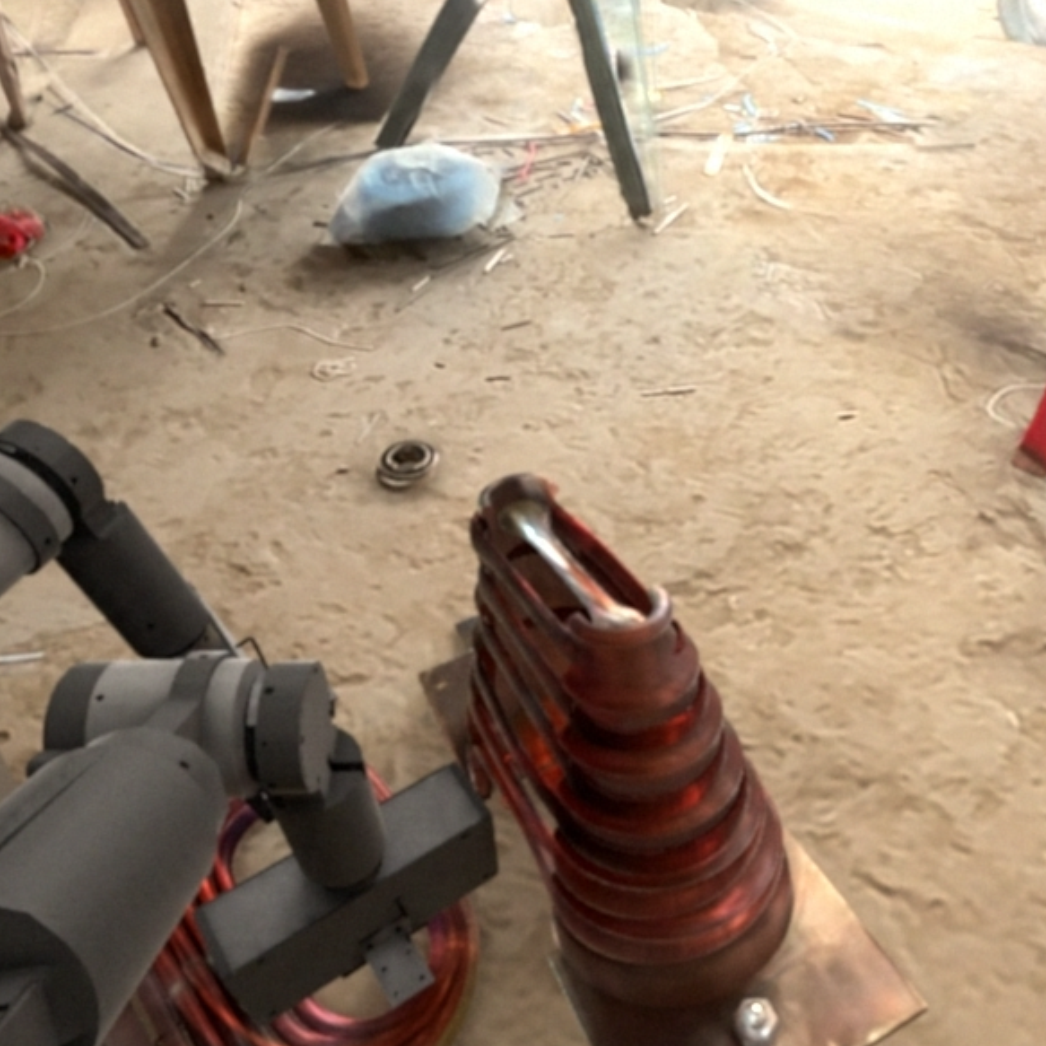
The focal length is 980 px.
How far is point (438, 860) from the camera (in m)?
0.557
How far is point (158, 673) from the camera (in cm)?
41.2
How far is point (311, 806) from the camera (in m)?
0.448
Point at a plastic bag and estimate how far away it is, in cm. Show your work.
Position in the image: (377, 214)
Edges: (337, 202), (494, 202)
Size in pixels = 494 − 337 = 157 px
Actual size ≈ 19.6 cm
Depth = focal length × actual size ÷ size in pixels = 980 × 19.6 ÷ 157 = 122.3 cm
